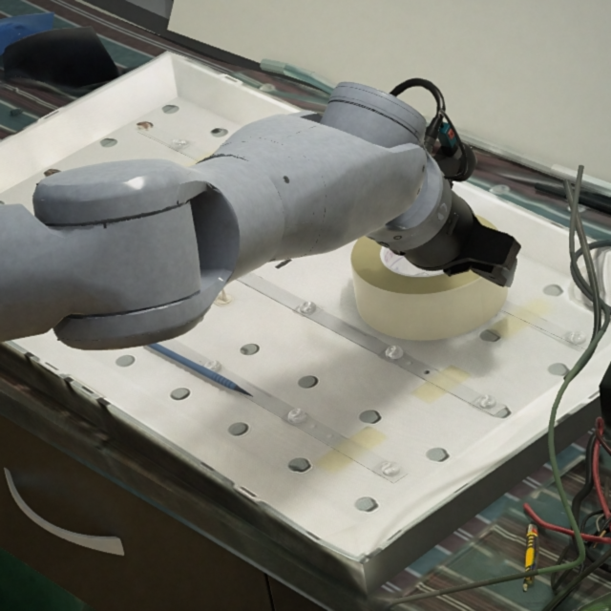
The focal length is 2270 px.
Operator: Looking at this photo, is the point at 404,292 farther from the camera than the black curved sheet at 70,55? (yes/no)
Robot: No.
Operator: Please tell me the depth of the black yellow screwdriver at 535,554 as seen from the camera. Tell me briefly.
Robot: Looks like 1.71 m.
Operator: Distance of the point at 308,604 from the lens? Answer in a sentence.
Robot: The depth is 1.80 m.
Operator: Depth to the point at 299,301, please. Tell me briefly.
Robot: 2.02 m, roughly.
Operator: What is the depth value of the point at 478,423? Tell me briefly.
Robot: Close to 1.84 m.
